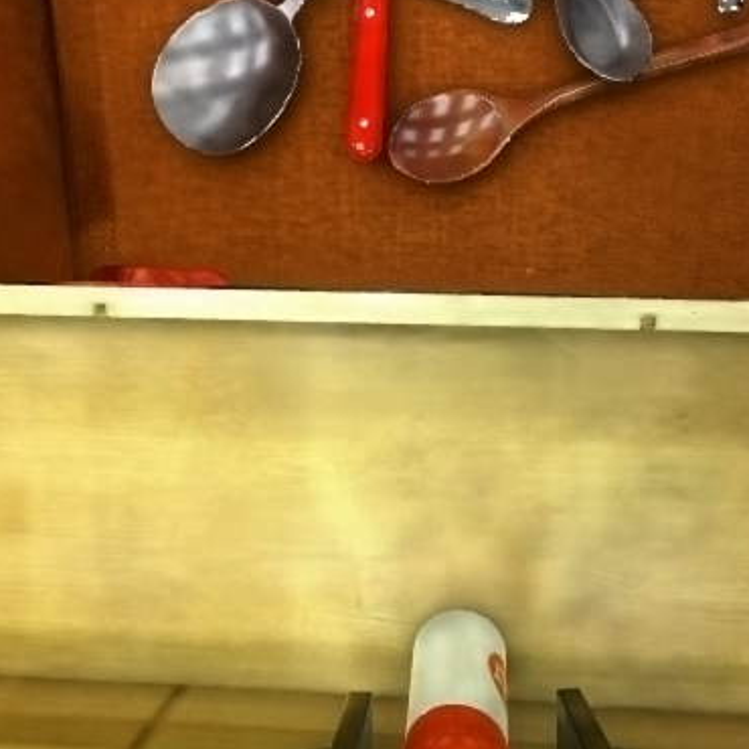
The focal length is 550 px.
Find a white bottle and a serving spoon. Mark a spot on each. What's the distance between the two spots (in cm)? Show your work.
White bottle: pixel (444, 687), depth ≈ 16.0 cm
Serving spoon: pixel (227, 43), depth ≈ 27.6 cm
Gap in the image plane ≈ 28.5 cm
Depth gap = 27.6 - 16.0 = 11.6 cm
Straight-line distance = √(gap in the image plane² + depth gap²) = √(28.5² + 11.6²) = 30.8 cm
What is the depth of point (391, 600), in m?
0.20
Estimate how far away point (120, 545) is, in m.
0.20
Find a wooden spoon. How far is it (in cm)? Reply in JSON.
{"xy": [446, 136], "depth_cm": 28.1}
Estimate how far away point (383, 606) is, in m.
0.20
